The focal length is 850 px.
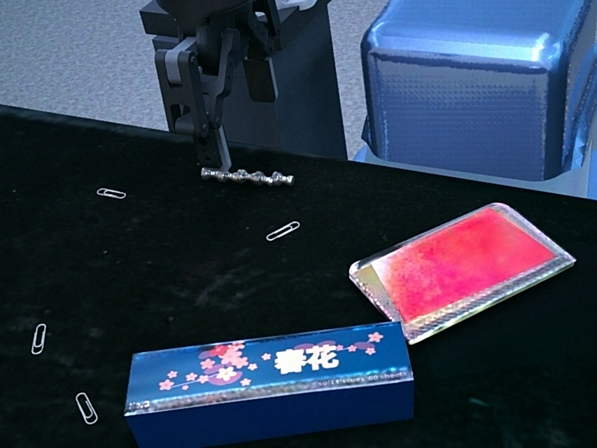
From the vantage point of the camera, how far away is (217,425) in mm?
481

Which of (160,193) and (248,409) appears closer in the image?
(248,409)

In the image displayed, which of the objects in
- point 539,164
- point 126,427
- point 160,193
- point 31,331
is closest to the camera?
point 126,427

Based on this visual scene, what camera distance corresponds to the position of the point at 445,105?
0.84m

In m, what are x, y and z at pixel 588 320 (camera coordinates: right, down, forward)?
(0.180, 0.060, 0.523)

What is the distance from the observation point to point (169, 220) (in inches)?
26.08

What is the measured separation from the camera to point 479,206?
62.1cm

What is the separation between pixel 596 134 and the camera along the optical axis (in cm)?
93.4

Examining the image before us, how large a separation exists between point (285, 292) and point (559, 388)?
191 mm

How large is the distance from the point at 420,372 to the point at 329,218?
16.3 centimetres

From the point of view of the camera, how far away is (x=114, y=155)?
0.75 meters

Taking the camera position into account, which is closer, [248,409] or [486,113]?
[248,409]

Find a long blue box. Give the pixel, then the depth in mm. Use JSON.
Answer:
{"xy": [319, 375], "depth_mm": 474}

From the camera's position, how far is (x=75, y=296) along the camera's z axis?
61.1cm

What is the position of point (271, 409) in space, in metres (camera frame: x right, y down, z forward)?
(-0.015, 0.104, 0.475)

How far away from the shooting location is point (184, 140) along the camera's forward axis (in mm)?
748

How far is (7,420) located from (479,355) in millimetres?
294

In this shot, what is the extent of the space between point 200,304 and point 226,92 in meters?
0.15
